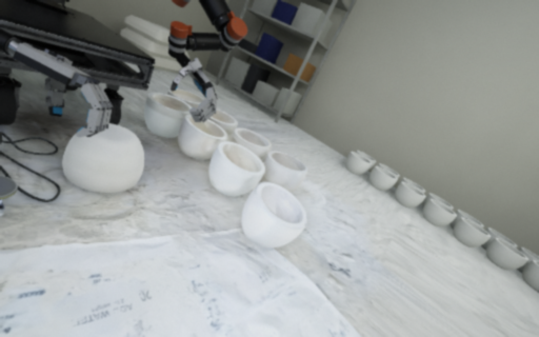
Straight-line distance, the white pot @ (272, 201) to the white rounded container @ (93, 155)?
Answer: 61.0cm
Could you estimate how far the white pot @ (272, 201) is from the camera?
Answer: 100.7cm
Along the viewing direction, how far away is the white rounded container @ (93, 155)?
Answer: 74.3cm
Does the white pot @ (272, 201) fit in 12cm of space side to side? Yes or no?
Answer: No
